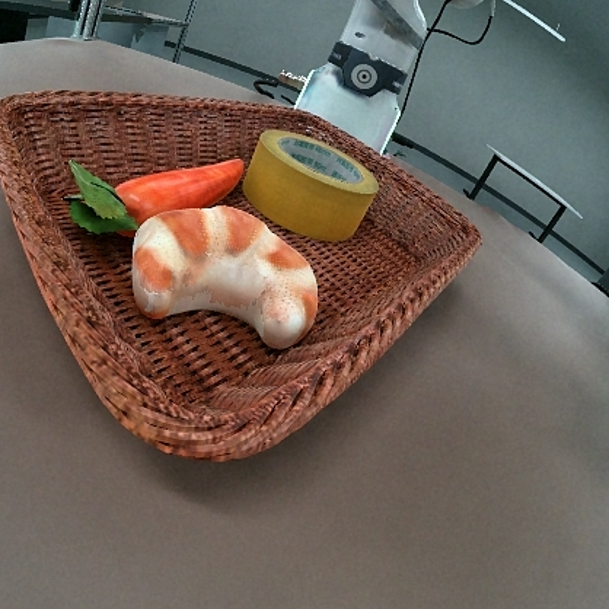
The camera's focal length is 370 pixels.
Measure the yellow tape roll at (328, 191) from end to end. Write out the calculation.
Real size ≈ 10.2 cm
Edges: (252, 159), (364, 215)
Size in the image = √((364 - 252)² + (215 - 159)²) = 125 px
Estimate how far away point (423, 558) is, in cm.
12.4
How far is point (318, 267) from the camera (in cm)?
26.4
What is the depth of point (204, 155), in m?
0.304
